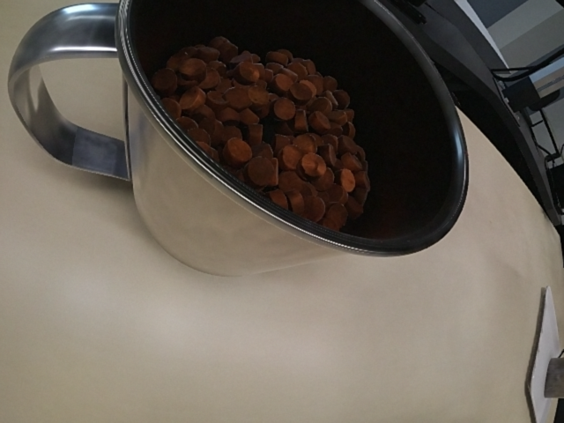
What depth does the camera see the spot at pixel (415, 257) at?
Answer:
Its depth is about 157 millimeters.
checking depth order, the spot at pixel (321, 392) or the white tray at pixel (544, 335) nearer the camera?
Answer:
The spot at pixel (321, 392).
Does the kibble pellet at pixel (247, 75) sit beyond the 50 millimeters mark from the camera? (Y/N)
Answer:
Y
How far does the camera sit from the spot at pixel (169, 328)?
Answer:
About 89 millimeters.
What's the distance between the kibble pellet at pixel (247, 75) and the white tray at pixel (544, 335)?
Answer:
Straight line: 541 millimeters.
